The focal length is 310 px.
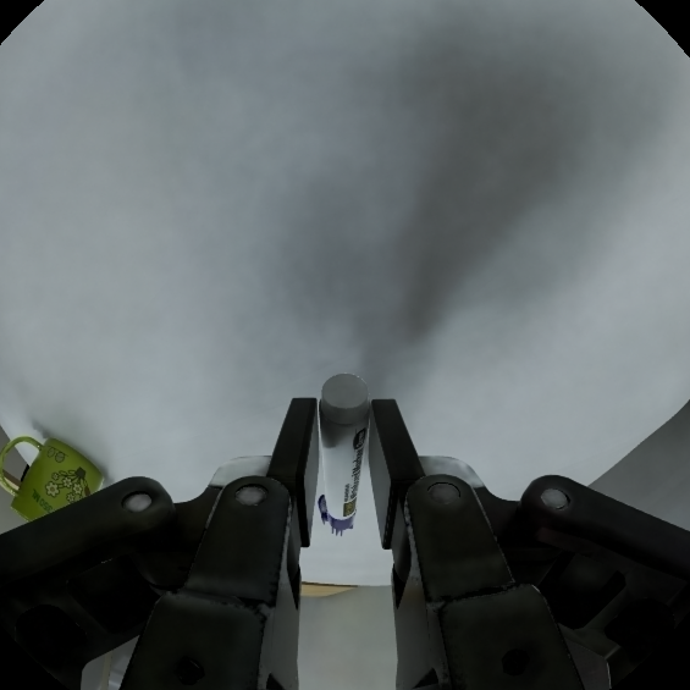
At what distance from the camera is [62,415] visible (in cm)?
18.4

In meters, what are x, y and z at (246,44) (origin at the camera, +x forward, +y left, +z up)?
(0.062, 0.032, 0.098)

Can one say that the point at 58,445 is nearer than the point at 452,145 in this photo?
No

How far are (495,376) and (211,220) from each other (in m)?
0.154

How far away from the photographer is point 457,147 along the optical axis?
8.6cm

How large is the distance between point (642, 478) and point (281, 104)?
81.4cm

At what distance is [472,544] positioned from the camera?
0.032 meters

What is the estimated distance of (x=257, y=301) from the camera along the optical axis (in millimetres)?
123

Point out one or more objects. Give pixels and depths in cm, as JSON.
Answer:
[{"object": "white marker", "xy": [336, 399], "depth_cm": 7.8}, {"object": "green cup", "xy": [60, 485], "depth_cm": 18.4}]

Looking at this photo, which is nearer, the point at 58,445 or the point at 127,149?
the point at 127,149

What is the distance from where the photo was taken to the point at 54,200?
0.085 m

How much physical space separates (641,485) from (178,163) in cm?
83.9

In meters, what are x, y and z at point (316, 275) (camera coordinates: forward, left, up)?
(0.117, 0.011, 0.027)

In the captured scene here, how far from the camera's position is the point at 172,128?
78 millimetres

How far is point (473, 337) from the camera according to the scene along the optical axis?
136 millimetres

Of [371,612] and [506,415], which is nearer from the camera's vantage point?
[506,415]

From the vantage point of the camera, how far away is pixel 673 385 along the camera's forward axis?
176 millimetres

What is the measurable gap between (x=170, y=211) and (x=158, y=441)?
0.170m
